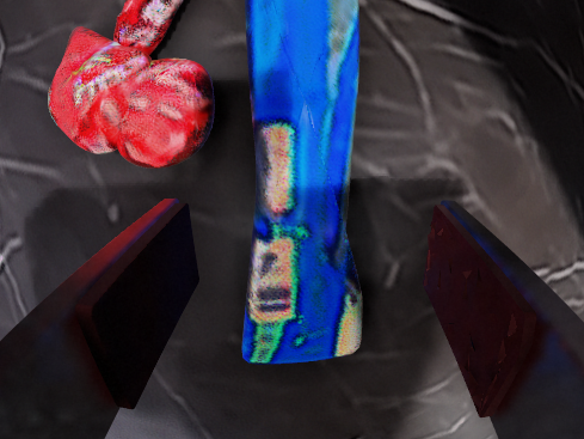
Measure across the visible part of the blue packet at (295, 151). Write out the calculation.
Physical size ≈ 3.0 cm
Edges: (255, 151), (352, 151)
Apparent size = 352 − 255 = 97 px
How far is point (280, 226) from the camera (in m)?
0.104
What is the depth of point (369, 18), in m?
0.116
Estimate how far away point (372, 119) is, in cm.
12.1
